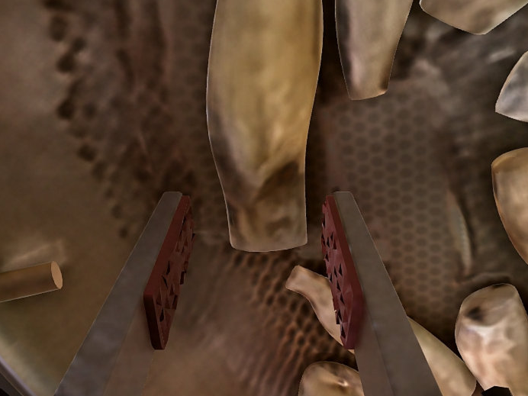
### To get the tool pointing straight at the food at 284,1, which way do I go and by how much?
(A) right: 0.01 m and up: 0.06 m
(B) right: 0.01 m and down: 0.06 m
(A) right: 0.01 m and up: 0.06 m

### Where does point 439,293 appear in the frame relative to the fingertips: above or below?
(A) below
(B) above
(A) below

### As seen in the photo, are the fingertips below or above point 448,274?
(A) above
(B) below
(A) above

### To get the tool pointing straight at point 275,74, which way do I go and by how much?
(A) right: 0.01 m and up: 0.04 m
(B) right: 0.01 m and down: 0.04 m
(A) right: 0.01 m and up: 0.04 m

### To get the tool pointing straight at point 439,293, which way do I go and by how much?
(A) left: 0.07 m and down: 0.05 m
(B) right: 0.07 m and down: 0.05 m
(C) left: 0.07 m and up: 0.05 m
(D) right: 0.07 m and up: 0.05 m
(B) right: 0.07 m and down: 0.05 m

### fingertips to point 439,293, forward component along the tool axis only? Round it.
0.02 m.

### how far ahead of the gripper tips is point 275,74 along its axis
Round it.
0.01 m.

